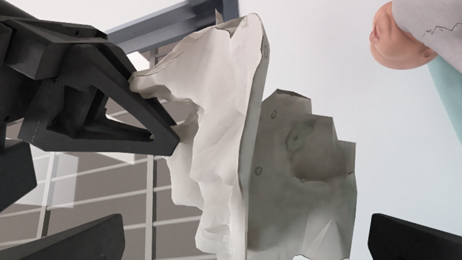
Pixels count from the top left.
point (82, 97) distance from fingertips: 12.4 centimeters
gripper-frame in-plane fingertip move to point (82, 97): 9.3 centimeters left, 3.7 centimeters up
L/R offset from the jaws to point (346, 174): 6.2 centimeters right
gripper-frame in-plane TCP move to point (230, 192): 0.6 centimeters left, 0.2 centimeters up
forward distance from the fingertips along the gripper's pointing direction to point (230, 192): 2.4 centimeters
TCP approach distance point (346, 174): 6.0 centimeters
